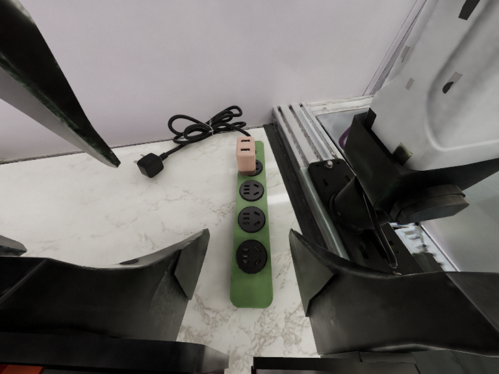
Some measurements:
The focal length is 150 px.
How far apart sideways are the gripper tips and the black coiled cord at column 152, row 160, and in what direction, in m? 0.169 metres to the left to line up with the black coiled cord at column 152, row 160.
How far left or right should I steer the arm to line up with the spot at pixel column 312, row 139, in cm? It comes to 13.2 centimetres to the right.
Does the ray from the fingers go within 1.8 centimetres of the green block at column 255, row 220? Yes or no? no
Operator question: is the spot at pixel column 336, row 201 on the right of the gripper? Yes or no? yes
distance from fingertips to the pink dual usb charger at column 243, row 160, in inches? Roughly 3.9 inches.
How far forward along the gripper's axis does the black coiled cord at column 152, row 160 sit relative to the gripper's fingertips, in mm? 142 millimetres from the fingertips.
